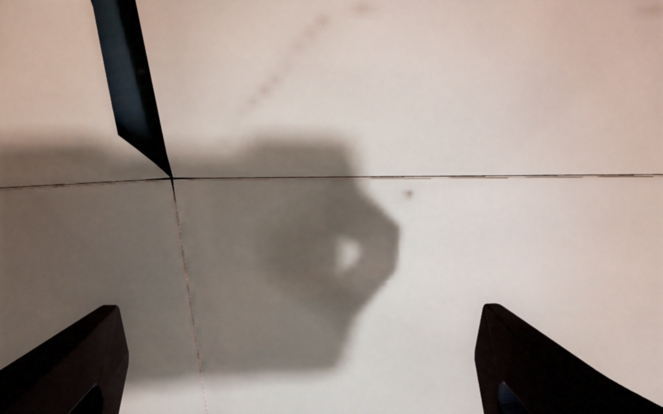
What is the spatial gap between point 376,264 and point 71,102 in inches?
3.03

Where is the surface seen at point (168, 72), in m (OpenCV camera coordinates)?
(-0.032, -0.026, 0.118)

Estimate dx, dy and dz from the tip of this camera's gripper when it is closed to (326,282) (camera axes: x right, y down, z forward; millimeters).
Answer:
(4, -5, 34)

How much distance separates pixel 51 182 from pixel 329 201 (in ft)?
0.20

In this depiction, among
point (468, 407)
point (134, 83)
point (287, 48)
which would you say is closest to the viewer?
point (287, 48)

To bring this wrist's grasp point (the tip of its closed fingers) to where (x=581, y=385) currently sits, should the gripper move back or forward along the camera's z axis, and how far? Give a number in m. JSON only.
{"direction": "back", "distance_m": 0.037}

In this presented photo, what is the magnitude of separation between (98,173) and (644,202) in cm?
12.4

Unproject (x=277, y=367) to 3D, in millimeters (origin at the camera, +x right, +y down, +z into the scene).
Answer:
(-15, 44, 165)

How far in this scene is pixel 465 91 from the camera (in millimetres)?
121

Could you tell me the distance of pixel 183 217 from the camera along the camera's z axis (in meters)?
0.14

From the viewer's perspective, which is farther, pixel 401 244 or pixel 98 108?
pixel 401 244

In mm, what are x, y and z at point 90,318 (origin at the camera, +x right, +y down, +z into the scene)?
(-41, 19, 102)

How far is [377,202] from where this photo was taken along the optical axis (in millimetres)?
138

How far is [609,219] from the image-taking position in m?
0.14

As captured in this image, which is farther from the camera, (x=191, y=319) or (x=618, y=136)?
(x=191, y=319)

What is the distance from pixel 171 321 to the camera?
0.15 meters

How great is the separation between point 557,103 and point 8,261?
0.13 metres

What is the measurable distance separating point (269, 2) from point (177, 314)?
0.08m

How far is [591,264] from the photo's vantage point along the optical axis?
148 millimetres

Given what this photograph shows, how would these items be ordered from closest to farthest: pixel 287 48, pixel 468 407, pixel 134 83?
1. pixel 287 48
2. pixel 134 83
3. pixel 468 407

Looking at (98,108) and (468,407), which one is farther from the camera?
(468,407)

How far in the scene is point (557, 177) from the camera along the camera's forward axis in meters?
0.14

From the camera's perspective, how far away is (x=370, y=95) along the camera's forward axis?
12.2 cm

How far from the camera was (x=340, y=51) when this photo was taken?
115 millimetres

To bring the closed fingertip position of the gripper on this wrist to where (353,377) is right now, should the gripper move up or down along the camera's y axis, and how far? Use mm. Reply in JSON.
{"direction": "down", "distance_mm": 24}

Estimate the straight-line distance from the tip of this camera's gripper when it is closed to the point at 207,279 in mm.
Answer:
42

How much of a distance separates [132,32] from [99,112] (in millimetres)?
22
